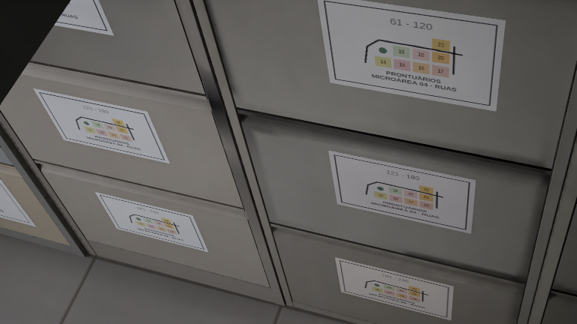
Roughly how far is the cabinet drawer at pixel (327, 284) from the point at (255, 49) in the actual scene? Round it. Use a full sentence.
Measured in 3D, the distance from the cabinet drawer at pixel (327, 284) to the point at (255, 49) is 65 cm.

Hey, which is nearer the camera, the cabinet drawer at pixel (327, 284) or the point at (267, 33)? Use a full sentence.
Of the cabinet drawer at pixel (327, 284) and the point at (267, 33), nearest the camera position is the point at (267, 33).

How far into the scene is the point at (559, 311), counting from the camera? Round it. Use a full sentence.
The picture puts the point at (559, 311) at a depth of 133 cm.

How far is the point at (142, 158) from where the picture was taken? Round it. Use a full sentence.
The distance from the camera to the point at (142, 158) is 138 cm.

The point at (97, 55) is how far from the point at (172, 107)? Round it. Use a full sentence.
The actual distance between the point at (172, 107) and the point at (97, 55) is close to 13 cm.

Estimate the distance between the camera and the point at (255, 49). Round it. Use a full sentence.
The camera is separated from the point at (255, 49) by 103 cm.

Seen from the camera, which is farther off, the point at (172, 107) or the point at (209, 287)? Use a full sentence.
Of the point at (172, 107) and the point at (209, 287), the one with the larger depth is the point at (209, 287).

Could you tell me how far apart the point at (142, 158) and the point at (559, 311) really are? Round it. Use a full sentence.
The point at (142, 158) and the point at (559, 311) are 74 cm apart.

